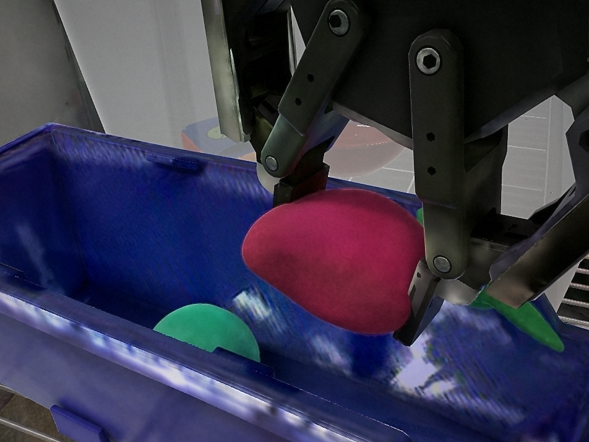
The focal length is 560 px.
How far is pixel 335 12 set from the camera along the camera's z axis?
135mm

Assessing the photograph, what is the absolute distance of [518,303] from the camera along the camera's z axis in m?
0.143

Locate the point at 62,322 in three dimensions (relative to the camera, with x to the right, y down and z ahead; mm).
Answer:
(-89, 39, 216)

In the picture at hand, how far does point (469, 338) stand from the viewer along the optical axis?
0.293 m

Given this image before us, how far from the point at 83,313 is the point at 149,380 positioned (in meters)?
0.039

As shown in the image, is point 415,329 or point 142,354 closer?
point 415,329

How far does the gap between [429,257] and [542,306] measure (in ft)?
0.462

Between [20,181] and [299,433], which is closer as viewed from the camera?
[299,433]

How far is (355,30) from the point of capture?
0.134 m

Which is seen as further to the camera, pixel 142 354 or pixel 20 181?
pixel 20 181

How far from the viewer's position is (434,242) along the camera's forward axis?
0.153 metres

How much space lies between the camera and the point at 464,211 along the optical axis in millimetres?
144

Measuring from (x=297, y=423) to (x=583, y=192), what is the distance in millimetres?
107

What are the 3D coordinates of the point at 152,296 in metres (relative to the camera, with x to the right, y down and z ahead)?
(-0.103, 0.055, 0.408)

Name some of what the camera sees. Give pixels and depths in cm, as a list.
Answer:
- pink toy (343, 277): 17.3 cm

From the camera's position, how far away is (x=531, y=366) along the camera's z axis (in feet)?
0.927

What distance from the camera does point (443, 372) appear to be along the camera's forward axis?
1.022ft

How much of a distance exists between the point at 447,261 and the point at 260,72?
9.3 cm
